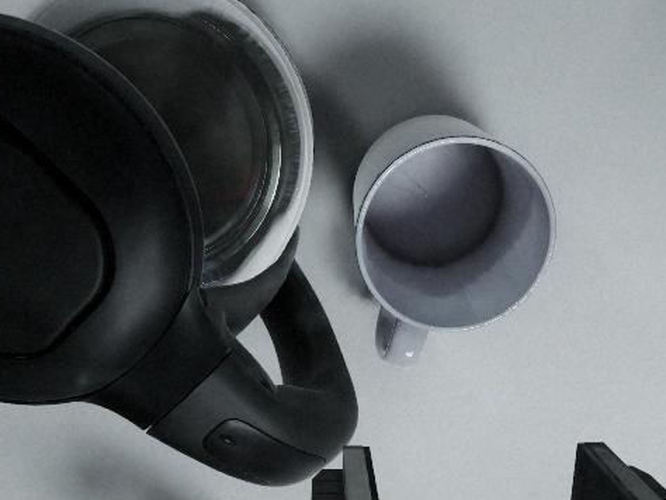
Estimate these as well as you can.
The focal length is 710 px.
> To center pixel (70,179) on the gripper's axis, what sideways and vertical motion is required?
The in-plane displacement from the gripper axis to pixel (70,179) amounts to 10.0 cm left and 6.8 cm up.
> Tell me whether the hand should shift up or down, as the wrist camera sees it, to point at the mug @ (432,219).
In the camera picture, the vertical way to aim at the mug @ (432,219) is up.
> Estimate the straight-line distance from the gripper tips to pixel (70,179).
The straight-line distance between the gripper tips and pixel (70,179) is 12.7 cm.
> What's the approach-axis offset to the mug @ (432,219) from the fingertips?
The approach-axis offset between the TCP and the mug @ (432,219) is 25.7 cm.
